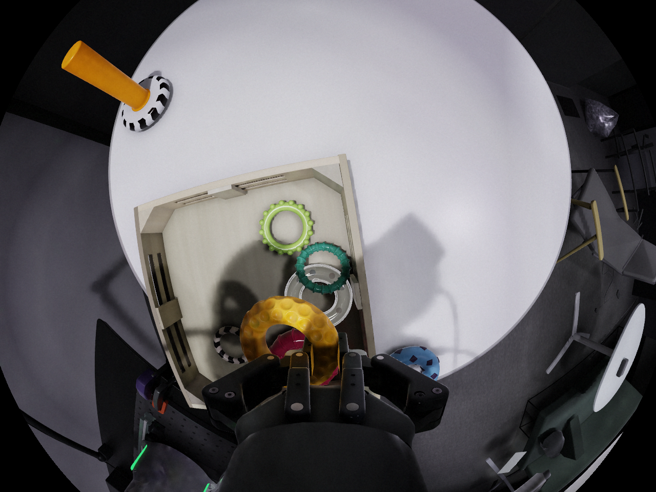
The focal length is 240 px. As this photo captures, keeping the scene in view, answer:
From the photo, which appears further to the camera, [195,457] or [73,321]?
[73,321]

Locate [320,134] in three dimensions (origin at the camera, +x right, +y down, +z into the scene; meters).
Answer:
(-0.010, -0.147, 0.292)

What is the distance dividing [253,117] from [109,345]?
0.511 meters

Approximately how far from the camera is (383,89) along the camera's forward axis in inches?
11.31

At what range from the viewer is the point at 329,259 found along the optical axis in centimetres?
29.9

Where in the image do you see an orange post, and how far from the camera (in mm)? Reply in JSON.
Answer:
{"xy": [152, 98], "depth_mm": 259}

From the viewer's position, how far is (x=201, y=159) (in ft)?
0.959

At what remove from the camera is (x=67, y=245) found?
77.6cm

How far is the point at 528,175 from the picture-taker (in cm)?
29.6

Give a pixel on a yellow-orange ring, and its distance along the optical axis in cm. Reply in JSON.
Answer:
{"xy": [322, 334], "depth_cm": 16.9}

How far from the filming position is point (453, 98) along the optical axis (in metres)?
0.288

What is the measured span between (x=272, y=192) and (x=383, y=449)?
286 mm

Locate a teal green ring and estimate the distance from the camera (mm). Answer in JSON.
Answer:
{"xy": [343, 255], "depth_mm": 283}

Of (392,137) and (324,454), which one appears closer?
(324,454)

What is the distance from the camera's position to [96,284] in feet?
3.164

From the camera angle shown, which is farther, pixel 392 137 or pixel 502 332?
pixel 502 332

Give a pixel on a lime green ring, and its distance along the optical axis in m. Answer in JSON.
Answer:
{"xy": [308, 229], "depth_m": 0.285}

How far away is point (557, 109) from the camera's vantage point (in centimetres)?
28.5

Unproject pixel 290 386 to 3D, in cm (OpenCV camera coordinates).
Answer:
(-1.9, 7.2, 10.7)

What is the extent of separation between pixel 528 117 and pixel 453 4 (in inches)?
11.42

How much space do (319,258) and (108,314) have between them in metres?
1.588
